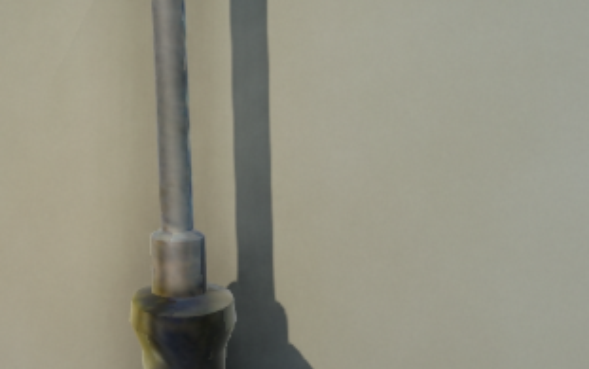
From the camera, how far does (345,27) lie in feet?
0.512

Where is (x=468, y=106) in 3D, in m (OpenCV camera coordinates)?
(0.027, -0.012, 0.158)

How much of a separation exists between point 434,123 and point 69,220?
2.31 inches

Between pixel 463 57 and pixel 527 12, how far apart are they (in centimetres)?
1.2

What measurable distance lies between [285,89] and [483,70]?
30mm

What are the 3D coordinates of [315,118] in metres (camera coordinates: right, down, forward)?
(0.003, -0.010, 0.158)

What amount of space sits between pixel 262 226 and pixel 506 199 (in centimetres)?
3.8

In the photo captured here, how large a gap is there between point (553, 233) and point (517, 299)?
12mm

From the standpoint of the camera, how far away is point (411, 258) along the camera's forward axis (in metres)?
0.162

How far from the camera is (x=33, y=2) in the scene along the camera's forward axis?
155mm

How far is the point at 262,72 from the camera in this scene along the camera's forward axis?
0.157 m

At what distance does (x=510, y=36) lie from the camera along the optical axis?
157 millimetres

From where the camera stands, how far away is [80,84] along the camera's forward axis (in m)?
0.157

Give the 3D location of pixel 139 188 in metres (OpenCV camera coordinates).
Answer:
(-0.024, 0.001, 0.159)

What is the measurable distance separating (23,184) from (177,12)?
4.1cm

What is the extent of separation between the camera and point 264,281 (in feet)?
0.532

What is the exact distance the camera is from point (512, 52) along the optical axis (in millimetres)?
157

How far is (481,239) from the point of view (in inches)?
6.37
